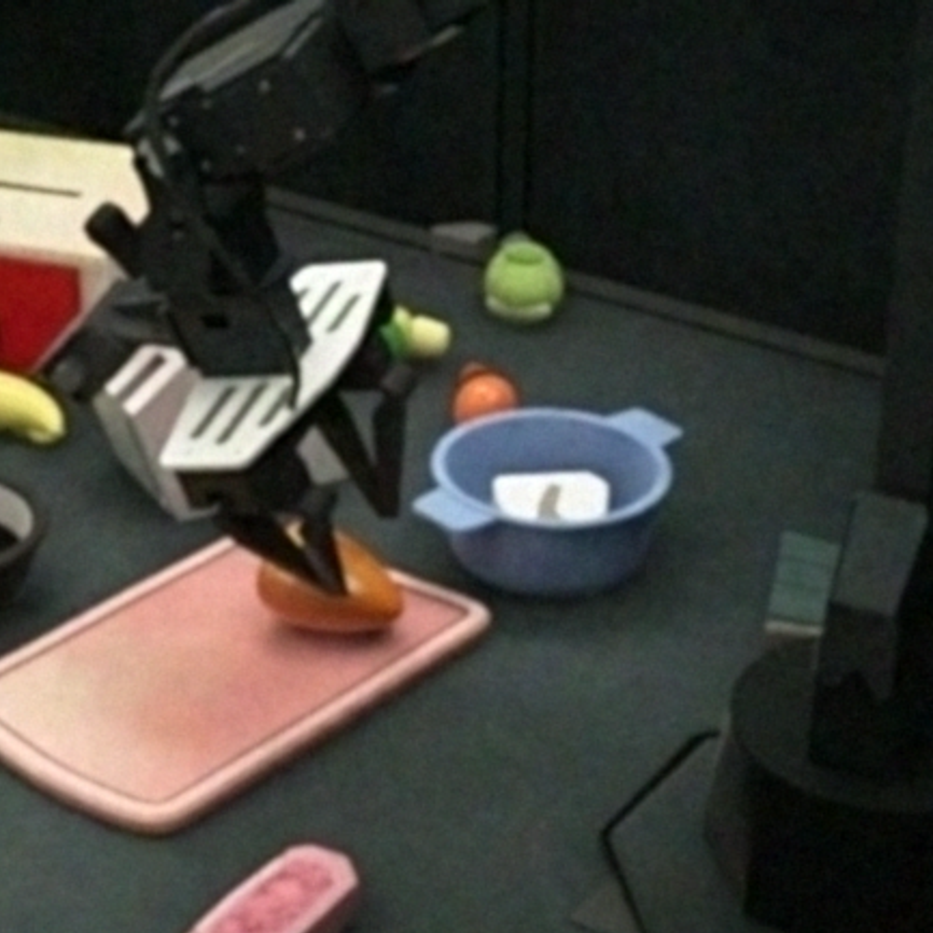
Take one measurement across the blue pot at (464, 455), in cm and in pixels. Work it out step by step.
Real size ≈ 11.4 cm
Edge pixels: (414, 503), (656, 503)
Size in the image = 656 − 414 = 242 px
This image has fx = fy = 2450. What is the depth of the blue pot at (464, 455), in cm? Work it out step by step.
Depth = focal length × real size / size in the image = 2450 × 11.4 / 242 = 115.4 cm
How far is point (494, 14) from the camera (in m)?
1.45
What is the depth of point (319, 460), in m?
1.27
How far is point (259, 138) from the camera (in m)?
0.92
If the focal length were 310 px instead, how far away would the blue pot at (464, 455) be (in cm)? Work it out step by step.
Depth = focal length × real size / size in the image = 310 × 11.4 / 242 = 14.6 cm
